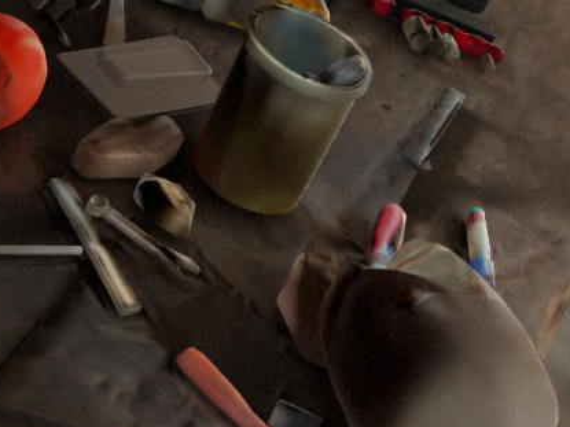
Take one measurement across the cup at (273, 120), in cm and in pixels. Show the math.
Actual size ~ 16.6 cm
Edge pixels: (232, 203), (324, 19)
Size in the image = sqrt((324 - 232)**2 + (203 - 19)**2) = 206 px
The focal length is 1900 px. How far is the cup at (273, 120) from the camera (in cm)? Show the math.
Distance from the camera = focal length * actual size / size in the image = 1900 * 16.6 / 206 = 153.1 cm
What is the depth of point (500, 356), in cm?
131.9
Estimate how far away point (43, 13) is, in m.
1.595
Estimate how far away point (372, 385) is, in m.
1.302
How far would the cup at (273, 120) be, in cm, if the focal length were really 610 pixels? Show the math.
Distance from the camera = focal length * actual size / size in the image = 610 * 16.6 / 206 = 49.2 cm
